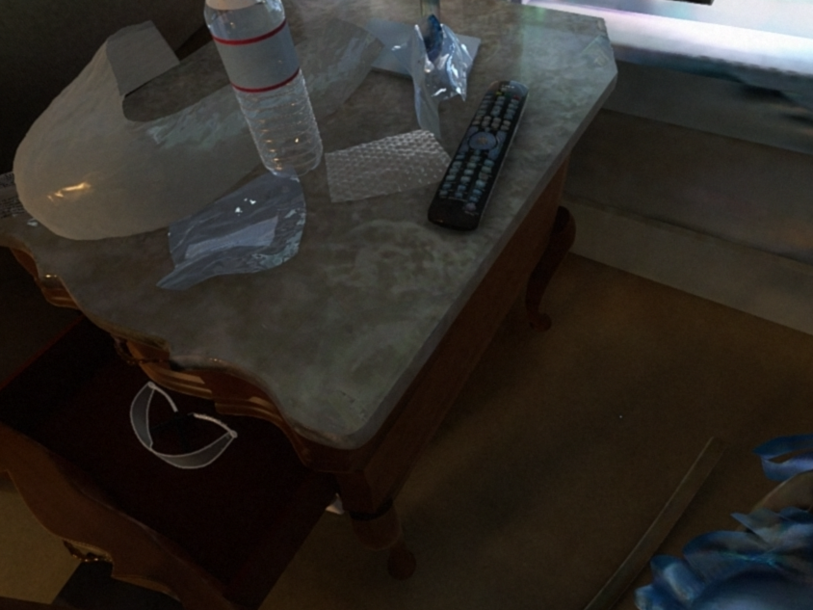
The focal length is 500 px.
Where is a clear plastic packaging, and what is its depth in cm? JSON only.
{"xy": [345, 179], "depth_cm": 50.0}
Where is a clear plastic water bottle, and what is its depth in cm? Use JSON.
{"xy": [270, 119], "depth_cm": 45.6}
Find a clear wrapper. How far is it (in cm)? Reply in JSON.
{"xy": [256, 214], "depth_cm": 47.6}
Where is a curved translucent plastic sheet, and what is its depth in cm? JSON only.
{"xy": [90, 173], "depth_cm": 42.6}
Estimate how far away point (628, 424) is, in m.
0.913
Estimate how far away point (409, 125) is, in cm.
55.3
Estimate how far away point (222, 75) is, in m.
0.649
